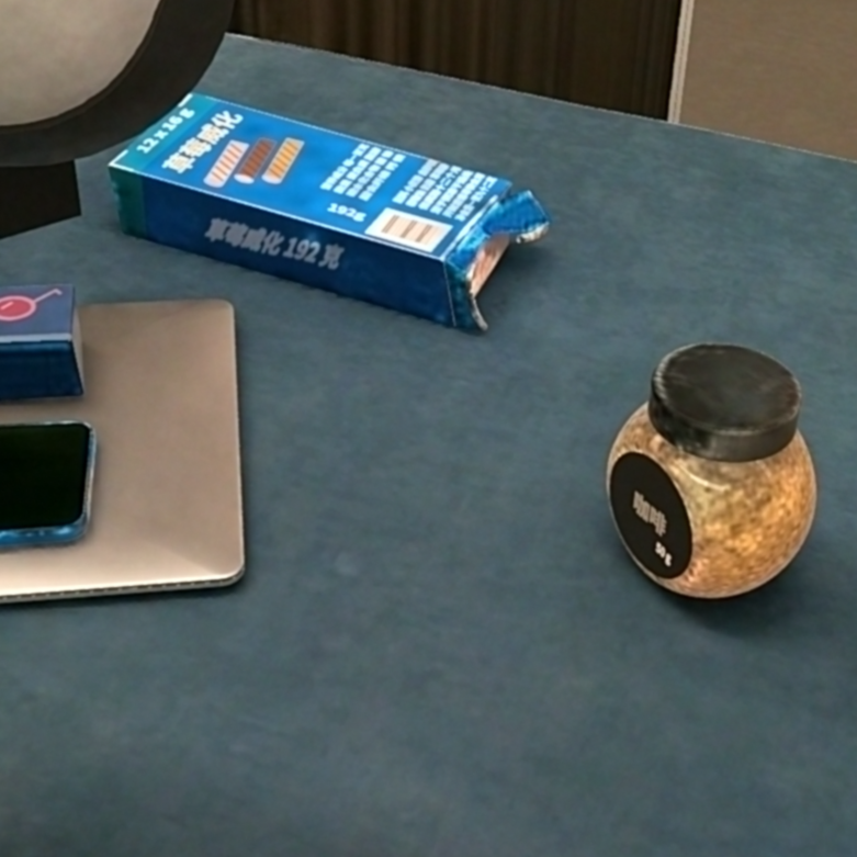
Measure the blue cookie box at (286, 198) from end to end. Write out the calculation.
True span ≈ 22.4 cm
Opposite edges: (121, 153), (498, 258)
Apparent span = √((498 − 121)² + (258 − 153)²) = 391 px
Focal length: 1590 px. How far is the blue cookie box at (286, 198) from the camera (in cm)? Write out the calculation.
Distance from the camera = focal length × true span / apparent span = 1590 × 22.4 / 391 = 91.1 cm
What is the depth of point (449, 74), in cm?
156.5
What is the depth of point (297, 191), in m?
0.89
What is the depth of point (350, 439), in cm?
78.2
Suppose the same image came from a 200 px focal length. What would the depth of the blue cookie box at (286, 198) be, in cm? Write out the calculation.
Distance from the camera = focal length × true span / apparent span = 200 × 22.4 / 391 = 11.5 cm
